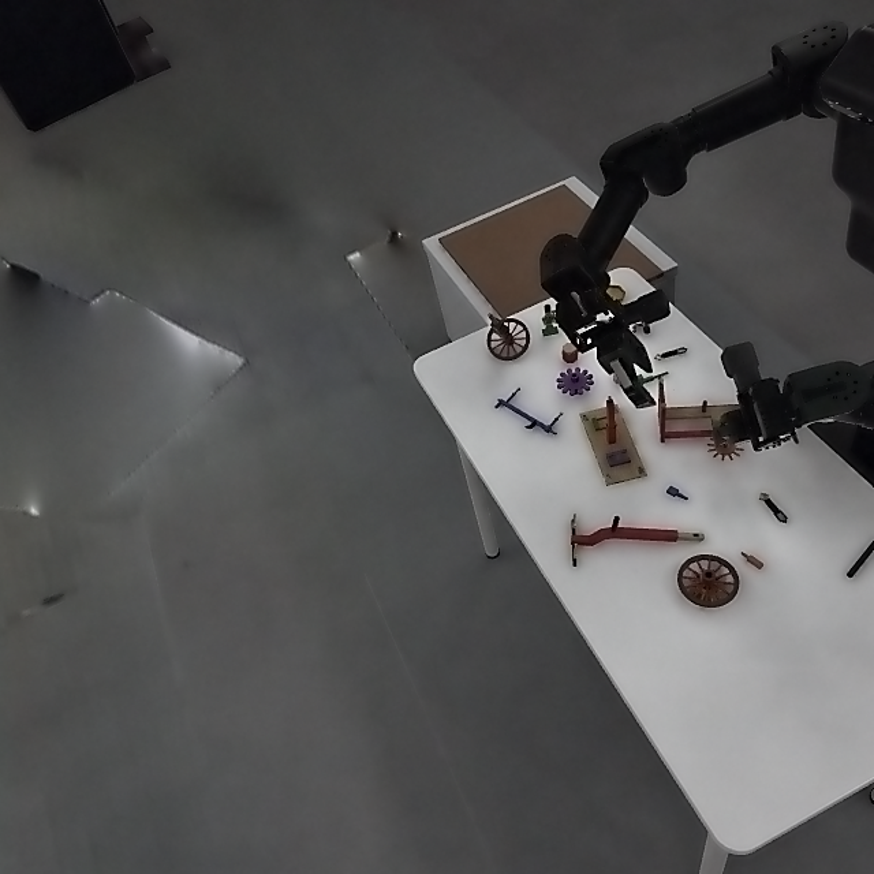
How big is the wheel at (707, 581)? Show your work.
Actual span ≈ 10.0 cm
Endpoints: (677, 581), (738, 581)
Span in the image = 738 - 677 = 61 px
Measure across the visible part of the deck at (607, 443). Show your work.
Actual span ≈ 8.3 cm
Endpoints: (593, 450), (630, 434)
Span in the image = √((630 - 593)² + (450 - 434)²) = 40 px
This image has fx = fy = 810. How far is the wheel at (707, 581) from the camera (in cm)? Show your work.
Depth = focal length × actual span / span in the image = 810 × 10.0 / 61 = 132.8 cm
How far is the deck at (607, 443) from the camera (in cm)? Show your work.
Depth = focal length × actual span / span in the image = 810 × 8.3 / 40 = 168.1 cm
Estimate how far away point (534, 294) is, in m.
2.46
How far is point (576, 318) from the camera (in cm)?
140.7
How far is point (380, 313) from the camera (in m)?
3.29
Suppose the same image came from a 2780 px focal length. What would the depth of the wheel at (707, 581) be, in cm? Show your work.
Depth = focal length × actual span / span in the image = 2780 × 10.0 / 61 = 455.7 cm
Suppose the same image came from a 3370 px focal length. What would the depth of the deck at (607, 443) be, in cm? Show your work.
Depth = focal length × actual span / span in the image = 3370 × 8.3 / 40 = 699.3 cm
